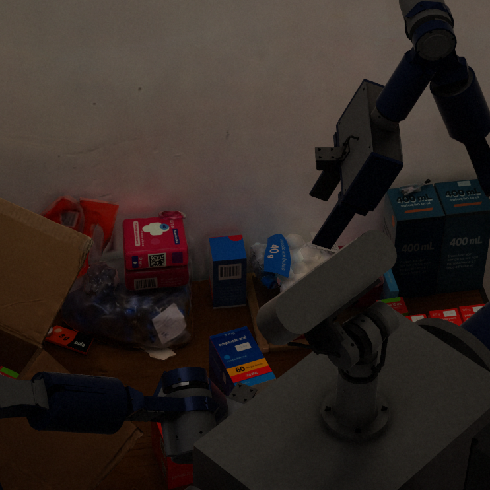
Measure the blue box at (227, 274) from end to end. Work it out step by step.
True span ≈ 11.3 cm
Edges: (227, 235), (228, 307)
Span in pixels = √((228 - 227)² + (307 - 235)²) = 72 px
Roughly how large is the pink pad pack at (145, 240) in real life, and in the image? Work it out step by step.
True span ≈ 9.1 cm
Edges: (122, 242), (186, 237)
Span in pixels = √((186 - 122)² + (242 - 237)²) = 64 px
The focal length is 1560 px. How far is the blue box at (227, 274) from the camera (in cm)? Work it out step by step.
Distance = focal length · true span / span in pixels = 1560 · 11.3 / 72 = 244.8 cm
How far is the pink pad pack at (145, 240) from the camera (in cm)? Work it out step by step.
Distance = focal length · true span / span in pixels = 1560 · 9.1 / 64 = 221.8 cm
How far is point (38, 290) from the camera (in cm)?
193.8
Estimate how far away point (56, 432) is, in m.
1.853
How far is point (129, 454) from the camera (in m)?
2.157
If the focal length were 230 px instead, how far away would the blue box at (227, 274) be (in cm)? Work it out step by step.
Distance = focal length · true span / span in pixels = 230 · 11.3 / 72 = 36.1 cm
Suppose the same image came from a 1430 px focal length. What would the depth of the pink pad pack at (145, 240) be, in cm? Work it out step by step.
Distance = focal length · true span / span in pixels = 1430 · 9.1 / 64 = 203.3 cm
